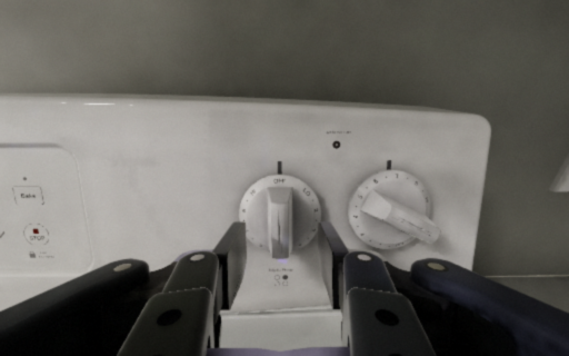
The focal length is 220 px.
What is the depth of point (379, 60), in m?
0.22
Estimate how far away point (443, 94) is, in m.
0.23
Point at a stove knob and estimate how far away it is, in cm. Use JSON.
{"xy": [278, 221], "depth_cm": 11.4}
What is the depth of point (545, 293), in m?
0.32
